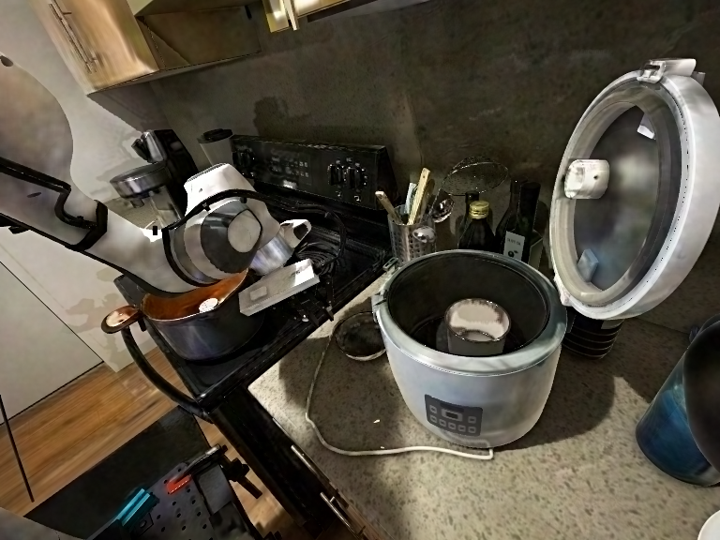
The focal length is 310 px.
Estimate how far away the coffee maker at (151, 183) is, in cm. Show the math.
Physical size ≈ 30.3 cm
Edge pixels: (129, 201), (190, 154)
Size in pixels = √((190 − 129)² + (201 − 154)²) = 77 px
Depth = focal length × physical size ÷ size in pixels = 310 × 30.3 ÷ 77 = 122.0 cm
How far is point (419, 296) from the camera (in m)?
0.604
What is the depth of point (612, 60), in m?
0.465
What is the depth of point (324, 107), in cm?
91.8
